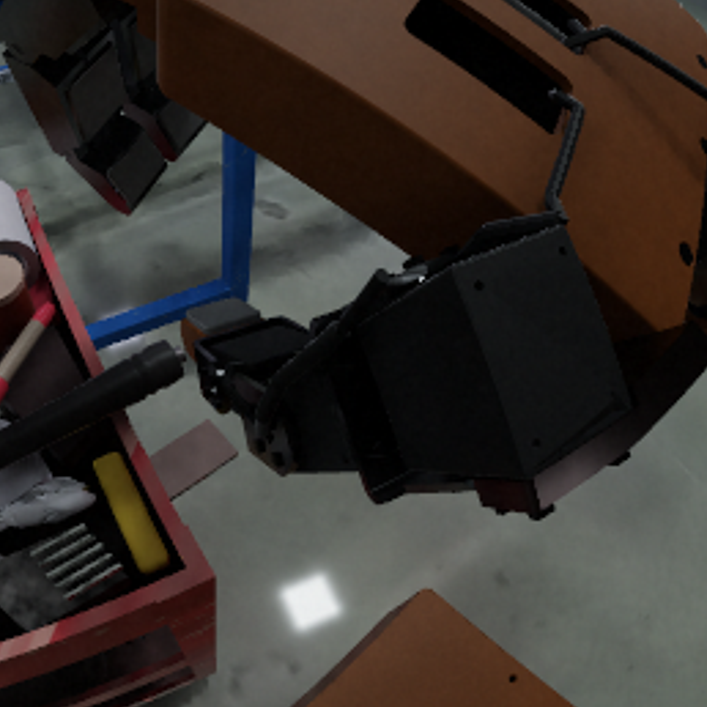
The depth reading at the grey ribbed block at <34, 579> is twenty-three centimetres.
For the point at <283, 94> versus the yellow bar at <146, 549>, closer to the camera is the point at <283, 94>.
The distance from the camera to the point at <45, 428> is twenty-five centimetres.
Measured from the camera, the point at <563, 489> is seven centimetres away.
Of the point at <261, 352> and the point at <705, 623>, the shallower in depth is the point at <261, 352>.
